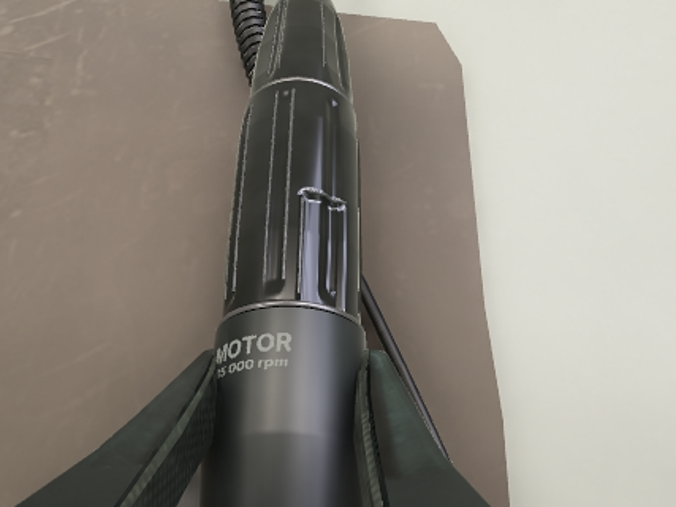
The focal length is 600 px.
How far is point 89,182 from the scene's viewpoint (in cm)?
15.6

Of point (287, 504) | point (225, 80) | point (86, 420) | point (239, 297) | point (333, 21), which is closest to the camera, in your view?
point (287, 504)

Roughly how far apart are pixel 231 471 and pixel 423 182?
0.311ft

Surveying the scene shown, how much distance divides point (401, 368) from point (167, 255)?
2.48 inches

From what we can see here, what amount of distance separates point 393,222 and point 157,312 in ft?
0.200

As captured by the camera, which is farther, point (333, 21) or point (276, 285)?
point (333, 21)

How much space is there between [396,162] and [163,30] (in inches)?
3.30

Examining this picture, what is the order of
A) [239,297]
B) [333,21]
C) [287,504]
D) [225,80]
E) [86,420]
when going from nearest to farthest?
[287,504] → [239,297] → [86,420] → [333,21] → [225,80]

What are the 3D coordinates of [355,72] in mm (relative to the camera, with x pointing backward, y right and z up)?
(-176, 5, 53)

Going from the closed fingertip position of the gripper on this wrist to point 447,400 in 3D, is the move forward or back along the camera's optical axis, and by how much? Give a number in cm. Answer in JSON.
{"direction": "forward", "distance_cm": 2.4}

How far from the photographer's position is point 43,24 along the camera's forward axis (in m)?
0.183

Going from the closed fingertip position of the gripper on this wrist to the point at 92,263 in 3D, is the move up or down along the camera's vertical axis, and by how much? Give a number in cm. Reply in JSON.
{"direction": "up", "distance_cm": 2.0}

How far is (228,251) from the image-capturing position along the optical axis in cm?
11.2

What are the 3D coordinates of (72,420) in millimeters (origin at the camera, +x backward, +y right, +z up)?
(-128, -56, -35)

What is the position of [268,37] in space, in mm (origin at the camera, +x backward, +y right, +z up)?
(-144, -17, 52)

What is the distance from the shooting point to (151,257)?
146 mm

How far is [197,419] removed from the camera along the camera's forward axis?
83 millimetres

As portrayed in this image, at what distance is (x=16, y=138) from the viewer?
0.534 feet

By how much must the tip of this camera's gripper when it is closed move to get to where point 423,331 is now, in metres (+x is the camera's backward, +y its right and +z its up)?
(-0.031, 0.028, 0.004)

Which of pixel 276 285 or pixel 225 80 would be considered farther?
pixel 225 80

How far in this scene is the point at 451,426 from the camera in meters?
0.128

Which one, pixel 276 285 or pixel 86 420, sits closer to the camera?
pixel 276 285

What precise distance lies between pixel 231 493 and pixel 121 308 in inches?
2.73

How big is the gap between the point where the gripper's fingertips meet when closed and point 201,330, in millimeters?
39

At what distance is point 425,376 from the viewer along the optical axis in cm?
13.3

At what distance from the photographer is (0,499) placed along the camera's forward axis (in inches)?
4.73

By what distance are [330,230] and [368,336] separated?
3.6 cm
